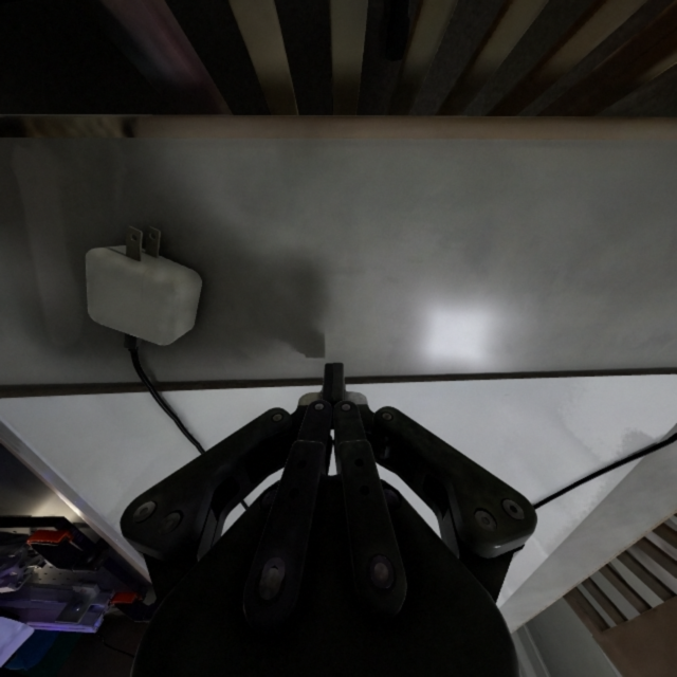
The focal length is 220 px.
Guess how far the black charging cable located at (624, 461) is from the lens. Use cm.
Estimated at 21.7 centimeters.
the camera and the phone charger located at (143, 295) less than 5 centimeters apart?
No
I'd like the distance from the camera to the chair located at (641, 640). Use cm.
The depth is 37.5 centimeters.
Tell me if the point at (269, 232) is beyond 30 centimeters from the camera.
No
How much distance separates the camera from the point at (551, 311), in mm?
The camera is 152 millimeters from the point at (551, 311).
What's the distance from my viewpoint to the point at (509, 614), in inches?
Estimated at 18.6 inches.
